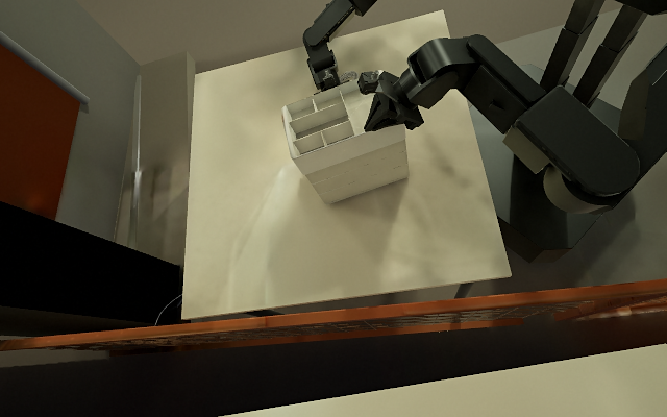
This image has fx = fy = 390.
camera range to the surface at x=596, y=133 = 0.531 meters.
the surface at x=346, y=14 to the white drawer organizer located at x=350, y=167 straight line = 0.433 meters.
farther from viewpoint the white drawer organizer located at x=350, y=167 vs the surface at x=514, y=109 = The white drawer organizer located at x=350, y=167.
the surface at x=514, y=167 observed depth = 1.433 meters.
